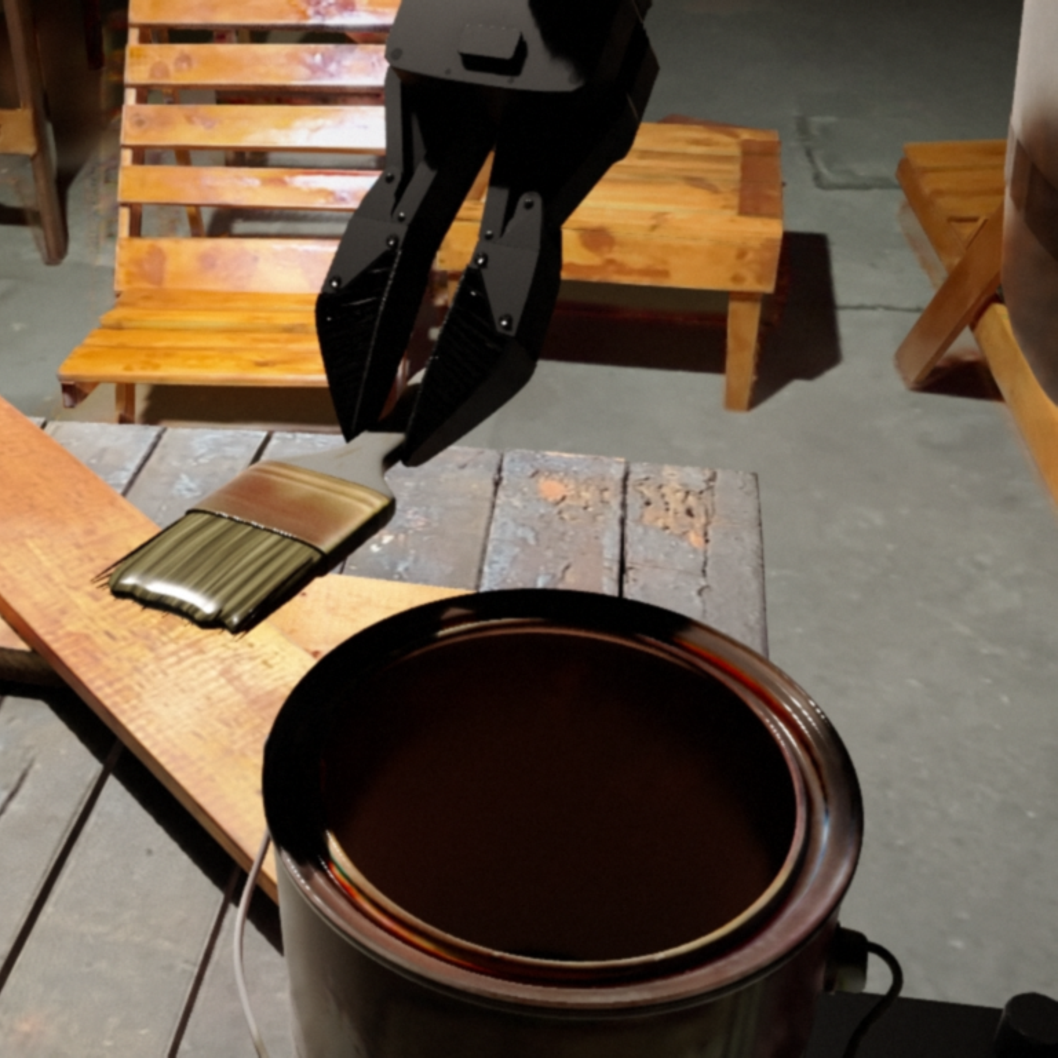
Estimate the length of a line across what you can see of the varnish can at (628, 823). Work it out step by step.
True size ≈ 16.6 cm
Edge pixels: (265, 823), (863, 823)
Apparent size = 863 - 265 = 598 px
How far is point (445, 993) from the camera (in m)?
0.346
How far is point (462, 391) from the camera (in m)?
0.473
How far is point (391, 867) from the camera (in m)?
0.529
